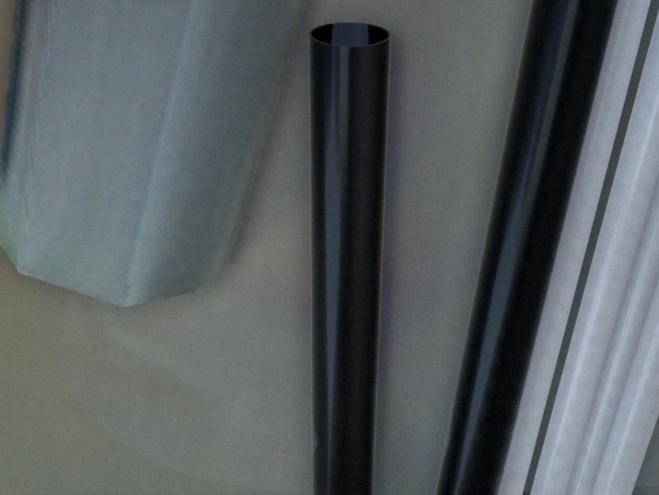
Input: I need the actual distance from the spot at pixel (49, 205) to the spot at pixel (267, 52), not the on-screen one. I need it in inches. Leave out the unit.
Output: 1.4
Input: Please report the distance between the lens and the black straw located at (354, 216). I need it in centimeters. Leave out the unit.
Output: 13.4
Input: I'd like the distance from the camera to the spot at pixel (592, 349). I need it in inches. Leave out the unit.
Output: 6.0
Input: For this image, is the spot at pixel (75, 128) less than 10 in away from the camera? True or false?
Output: True
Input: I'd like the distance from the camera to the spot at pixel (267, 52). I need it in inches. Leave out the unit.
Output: 4.8
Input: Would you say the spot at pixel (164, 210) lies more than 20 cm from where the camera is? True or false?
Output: False
